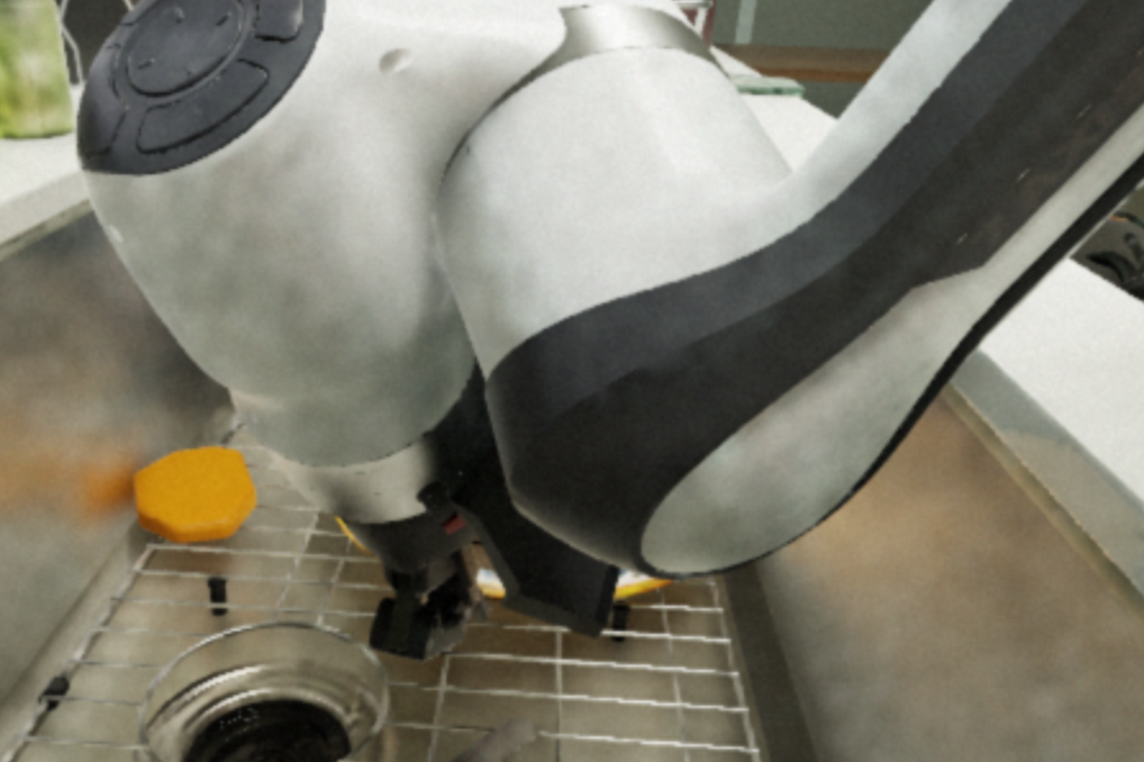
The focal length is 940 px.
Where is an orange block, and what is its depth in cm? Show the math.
Position in the image: (196, 504)
Edge pixels: (136, 503), (253, 486)
Size in pixels = sqrt((253 - 136)^2 + (503 - 486)^2) = 118 px
True size: about 7.3 cm
Depth = focal length * true size / size in pixels = 940 * 7.3 / 118 = 58.2 cm
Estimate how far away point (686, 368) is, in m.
0.185
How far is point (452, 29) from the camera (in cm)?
22.7
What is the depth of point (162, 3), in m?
0.226
